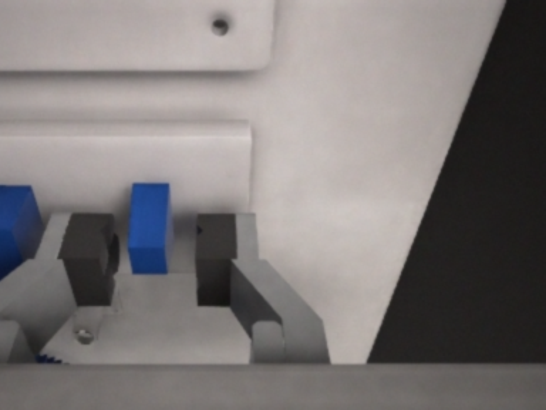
longest extent of the blue block seen at x=145, y=217: 22 millimetres
